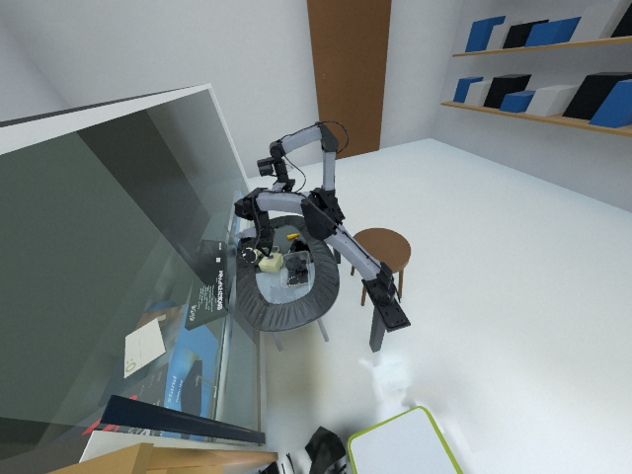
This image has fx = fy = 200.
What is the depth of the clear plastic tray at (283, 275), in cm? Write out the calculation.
Real size: about 13.5 cm
Edge pixels: (281, 269), (311, 269)
Apparent size = 311 - 281 = 30 px
Depth = focal length * real size / apparent size = 200 * 13.5 / 30 = 90.0 cm
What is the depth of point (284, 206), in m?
0.583
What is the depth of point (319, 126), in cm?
83.7
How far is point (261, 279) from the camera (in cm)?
86.3
